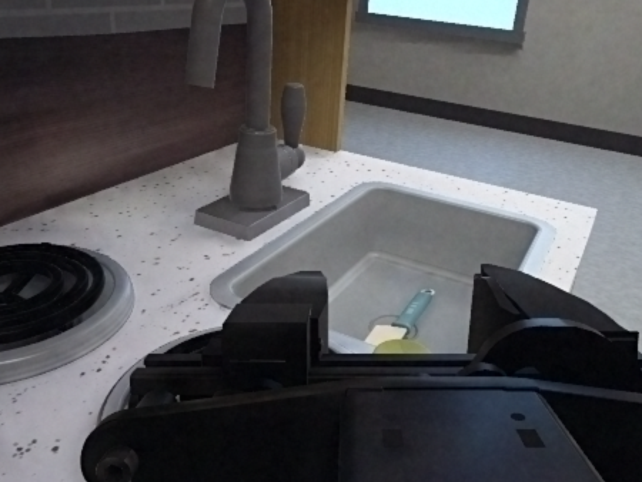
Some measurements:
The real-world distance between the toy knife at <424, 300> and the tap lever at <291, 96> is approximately 20.3 cm.
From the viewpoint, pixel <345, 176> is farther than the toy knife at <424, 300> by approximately 9.7 cm.
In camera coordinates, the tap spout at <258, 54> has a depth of 43.0 cm.
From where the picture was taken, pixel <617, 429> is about 8.3 cm away.
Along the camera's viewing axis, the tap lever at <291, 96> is 48.8 cm out.
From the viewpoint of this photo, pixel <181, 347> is 29.9 cm away.
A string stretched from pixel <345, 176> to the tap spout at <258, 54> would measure 19.3 cm.
